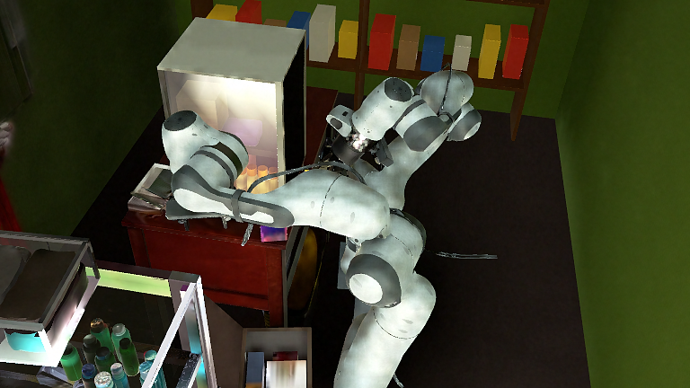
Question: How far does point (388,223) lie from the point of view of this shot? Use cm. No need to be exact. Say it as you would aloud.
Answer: One hundred twenty-six centimetres.

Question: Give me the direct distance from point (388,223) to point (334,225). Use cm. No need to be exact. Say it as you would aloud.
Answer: Eleven centimetres.

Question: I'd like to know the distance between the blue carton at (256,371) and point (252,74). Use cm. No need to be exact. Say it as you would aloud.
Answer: Eighty-seven centimetres.

